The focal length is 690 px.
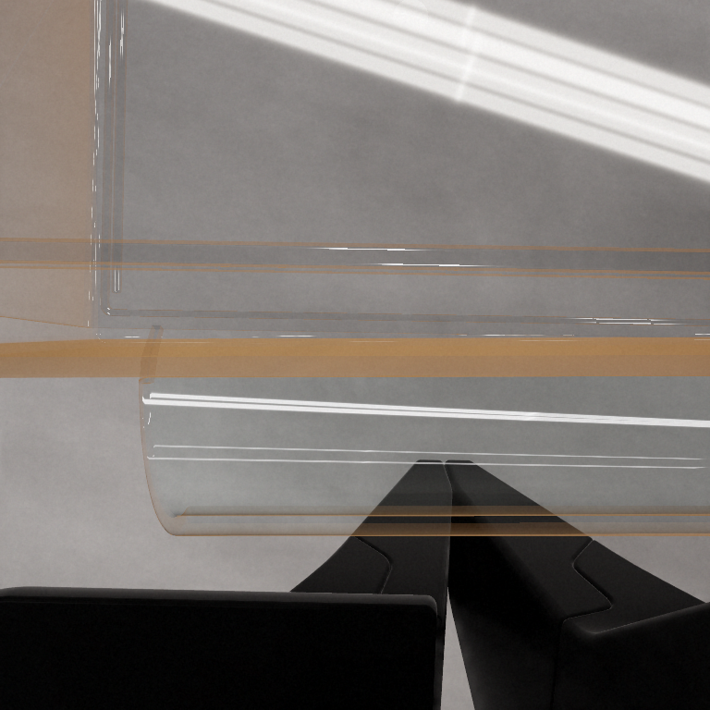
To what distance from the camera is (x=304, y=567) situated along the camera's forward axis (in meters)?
0.163

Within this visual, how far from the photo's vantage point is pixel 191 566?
0.163m

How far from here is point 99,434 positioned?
0.163m

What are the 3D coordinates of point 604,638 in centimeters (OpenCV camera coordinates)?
(1.8, 2.0, 5.0)

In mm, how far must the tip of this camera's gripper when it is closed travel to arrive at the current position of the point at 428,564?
43

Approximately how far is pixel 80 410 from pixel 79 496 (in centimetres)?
2.0

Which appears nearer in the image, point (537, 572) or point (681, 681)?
point (681, 681)

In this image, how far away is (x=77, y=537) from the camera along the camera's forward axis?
16.3 cm

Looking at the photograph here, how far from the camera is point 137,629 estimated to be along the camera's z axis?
36 millimetres

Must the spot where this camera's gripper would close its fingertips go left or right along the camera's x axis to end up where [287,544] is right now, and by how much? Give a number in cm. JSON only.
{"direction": "left", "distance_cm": 3.0}

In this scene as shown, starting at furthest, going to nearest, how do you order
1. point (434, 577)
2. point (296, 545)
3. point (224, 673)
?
point (296, 545) → point (434, 577) → point (224, 673)

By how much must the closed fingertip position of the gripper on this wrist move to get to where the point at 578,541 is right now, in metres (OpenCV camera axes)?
(0.010, -0.002, -0.036)

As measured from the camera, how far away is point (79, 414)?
164 millimetres

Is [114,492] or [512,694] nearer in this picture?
[512,694]

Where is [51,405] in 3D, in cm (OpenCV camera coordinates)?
(-7.2, 1.2, 16.4)

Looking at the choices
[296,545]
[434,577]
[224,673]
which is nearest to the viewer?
[224,673]

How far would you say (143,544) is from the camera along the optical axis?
0.163 m

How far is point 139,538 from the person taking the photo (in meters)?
0.163

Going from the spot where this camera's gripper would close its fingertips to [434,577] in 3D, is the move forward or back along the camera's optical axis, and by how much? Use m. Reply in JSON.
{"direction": "back", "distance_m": 0.045}

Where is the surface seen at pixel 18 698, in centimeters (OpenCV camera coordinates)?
(-1.8, 1.9, 3.7)

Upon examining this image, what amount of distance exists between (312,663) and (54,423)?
145 millimetres

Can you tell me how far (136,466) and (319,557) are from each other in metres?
0.049

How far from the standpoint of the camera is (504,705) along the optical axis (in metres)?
0.074

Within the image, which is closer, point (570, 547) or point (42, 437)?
point (570, 547)

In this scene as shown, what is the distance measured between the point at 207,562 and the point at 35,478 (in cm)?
4.6

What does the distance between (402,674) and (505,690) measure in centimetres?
4.4

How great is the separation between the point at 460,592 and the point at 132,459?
99mm
